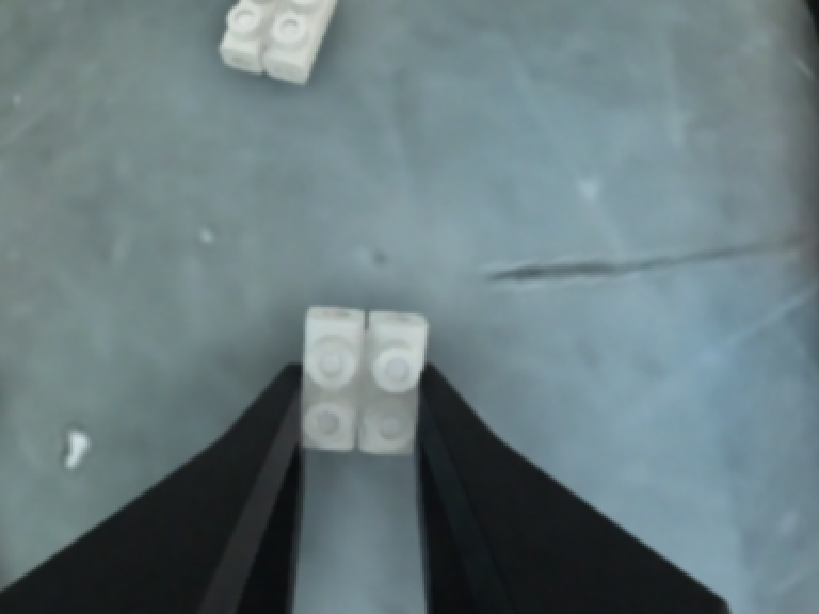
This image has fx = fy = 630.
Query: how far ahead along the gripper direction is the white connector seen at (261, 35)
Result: About 5.4 centimeters.
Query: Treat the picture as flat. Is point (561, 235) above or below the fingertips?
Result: In the picture, point (561, 235) is above the fingertips.
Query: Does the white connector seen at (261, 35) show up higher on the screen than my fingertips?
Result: Yes.
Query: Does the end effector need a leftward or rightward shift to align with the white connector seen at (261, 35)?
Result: Left, no doubt.
